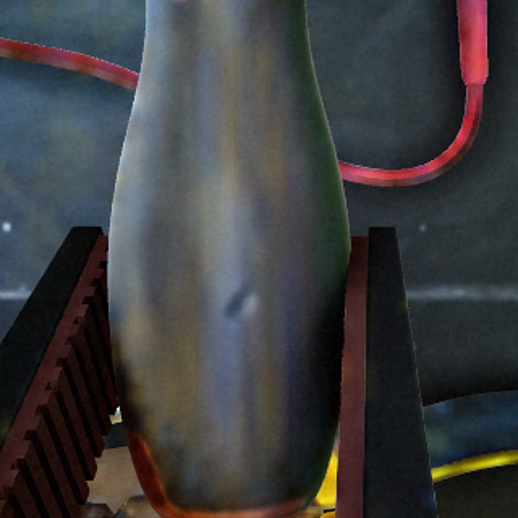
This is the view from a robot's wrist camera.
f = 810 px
how far till the fingertips are even with the red probe
[A] 3.1 inches
[B] 6.1 inches
[C] 11.9 inches
A
Am I to the right of the red probe, meaning I should slide left?
[A] Yes
[B] No
B
